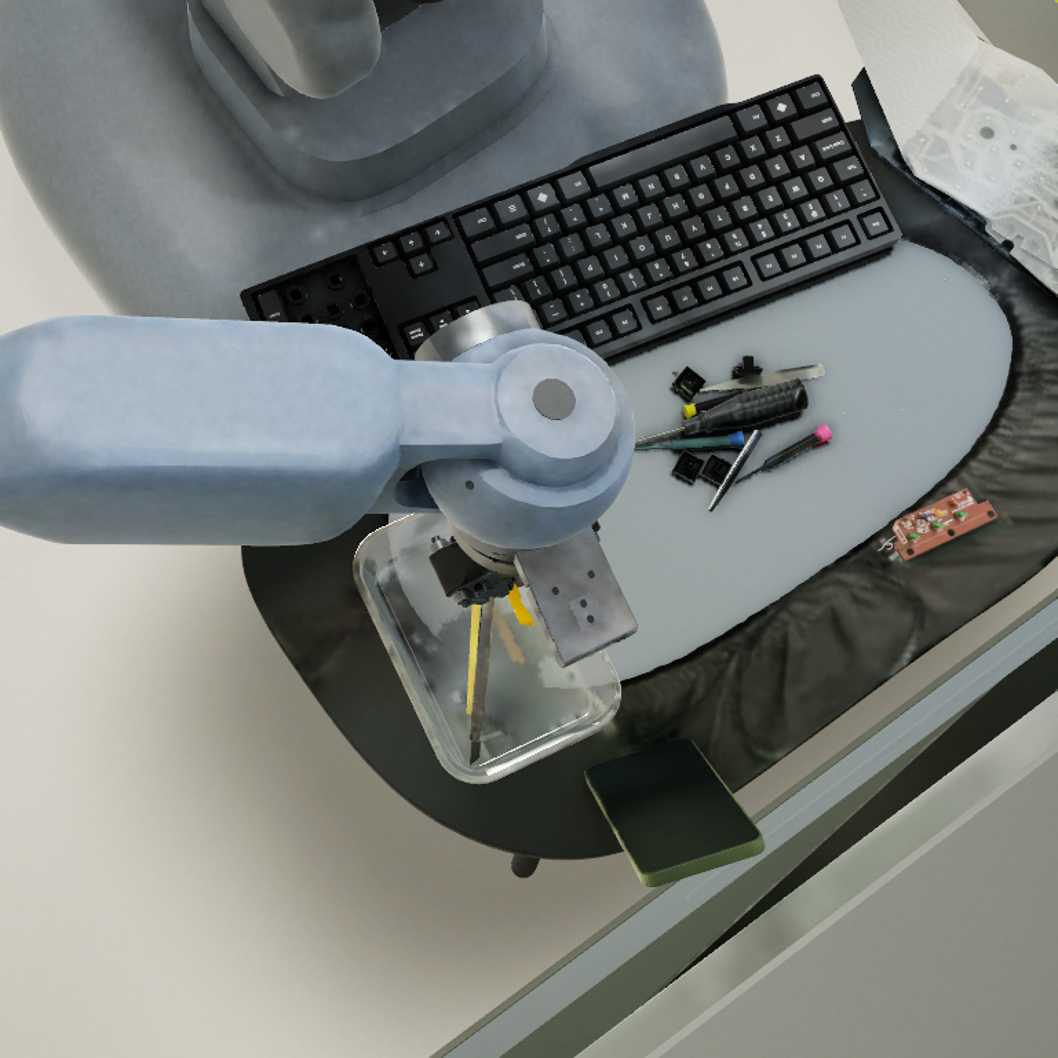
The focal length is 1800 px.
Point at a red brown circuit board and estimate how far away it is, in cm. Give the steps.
Position in the image: (945, 515)
Opposite edges: (925, 507), (942, 543)
Size in pixels = √((942 - 925)² + (543 - 507)²) = 40 px
Physical size ≈ 2.7 cm
Depth = focal length · physical size / size in pixels = 1800 · 2.7 / 40 = 121.5 cm
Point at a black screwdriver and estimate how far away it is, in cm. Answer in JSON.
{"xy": [795, 398], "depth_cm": 118.0}
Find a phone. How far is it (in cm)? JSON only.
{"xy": [668, 845], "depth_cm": 100.1}
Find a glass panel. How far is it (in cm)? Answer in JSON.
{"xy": [842, 777], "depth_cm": 115.4}
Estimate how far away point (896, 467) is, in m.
1.19
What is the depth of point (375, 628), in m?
1.15
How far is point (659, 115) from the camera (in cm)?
144.4
